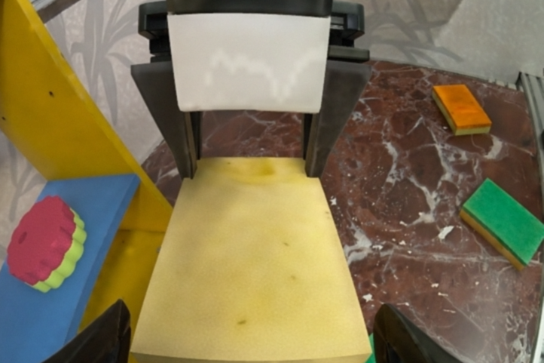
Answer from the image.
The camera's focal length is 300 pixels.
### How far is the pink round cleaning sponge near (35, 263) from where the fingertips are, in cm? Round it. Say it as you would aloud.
Twenty-five centimetres

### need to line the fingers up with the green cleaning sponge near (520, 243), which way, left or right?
Right

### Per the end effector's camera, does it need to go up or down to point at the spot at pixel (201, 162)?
Up

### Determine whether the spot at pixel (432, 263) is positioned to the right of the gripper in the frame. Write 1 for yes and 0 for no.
1

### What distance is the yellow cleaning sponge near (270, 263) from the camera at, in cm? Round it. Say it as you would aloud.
Ten centimetres

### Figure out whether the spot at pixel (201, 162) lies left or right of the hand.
Left

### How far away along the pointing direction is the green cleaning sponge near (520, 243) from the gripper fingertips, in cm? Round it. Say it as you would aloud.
Thirteen centimetres

